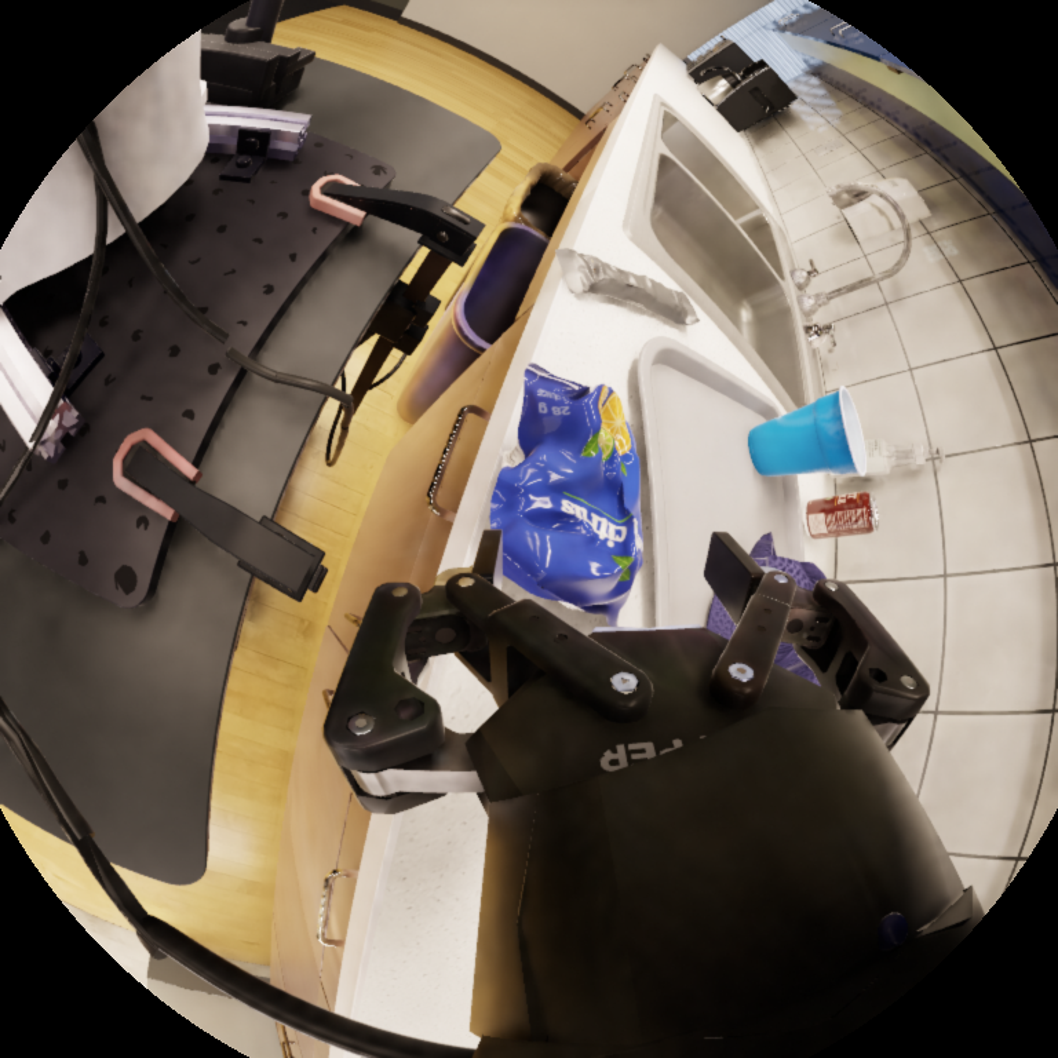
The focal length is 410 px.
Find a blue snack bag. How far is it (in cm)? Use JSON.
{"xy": [572, 464], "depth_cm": 19.1}
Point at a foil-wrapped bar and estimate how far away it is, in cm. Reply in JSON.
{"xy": [637, 292], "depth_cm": 30.1}
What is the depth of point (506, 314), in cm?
100.5
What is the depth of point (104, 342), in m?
0.104
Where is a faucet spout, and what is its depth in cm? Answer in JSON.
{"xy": [889, 272], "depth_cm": 48.8}
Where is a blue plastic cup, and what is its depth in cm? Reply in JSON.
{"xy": [803, 449], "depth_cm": 33.7}
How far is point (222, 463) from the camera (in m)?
0.152
